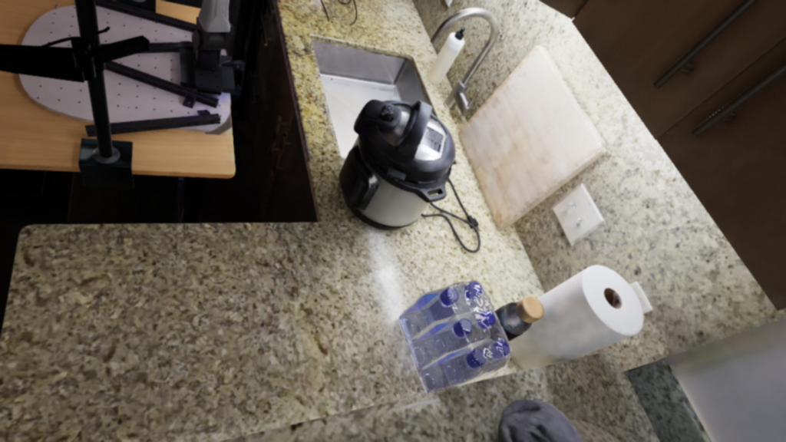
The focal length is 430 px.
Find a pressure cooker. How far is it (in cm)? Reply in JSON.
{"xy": [360, 170], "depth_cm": 96.2}
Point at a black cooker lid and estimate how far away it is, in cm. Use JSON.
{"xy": [424, 153], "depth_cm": 94.6}
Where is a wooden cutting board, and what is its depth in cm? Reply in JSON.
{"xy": [528, 130], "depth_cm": 119.3}
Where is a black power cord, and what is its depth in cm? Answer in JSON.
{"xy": [470, 221], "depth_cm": 122.4}
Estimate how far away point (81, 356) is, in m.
0.707
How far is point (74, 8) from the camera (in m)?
1.182
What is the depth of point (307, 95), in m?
1.258
